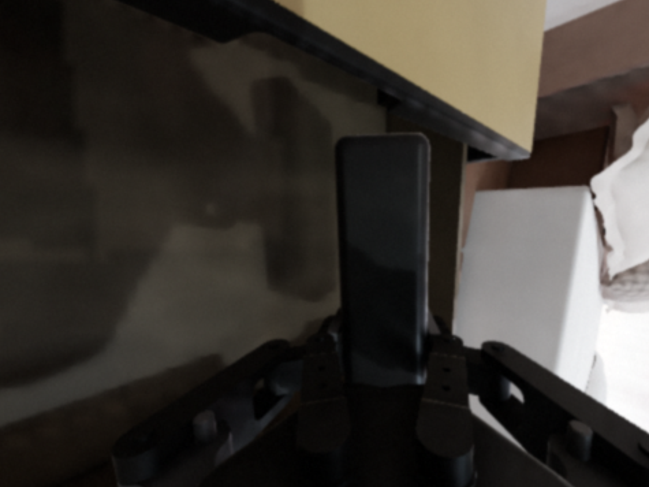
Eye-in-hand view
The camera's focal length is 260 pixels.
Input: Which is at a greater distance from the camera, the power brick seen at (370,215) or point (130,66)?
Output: point (130,66)
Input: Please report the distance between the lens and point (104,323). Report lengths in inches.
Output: 8.1
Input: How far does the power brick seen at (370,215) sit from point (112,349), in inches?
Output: 8.3
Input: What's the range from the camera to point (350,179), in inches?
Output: 4.1
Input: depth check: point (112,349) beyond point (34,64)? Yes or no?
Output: Yes.
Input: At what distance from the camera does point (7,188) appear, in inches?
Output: 7.1
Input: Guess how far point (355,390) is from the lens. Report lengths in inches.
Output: 3.1
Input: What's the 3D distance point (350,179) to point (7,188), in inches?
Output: 7.7
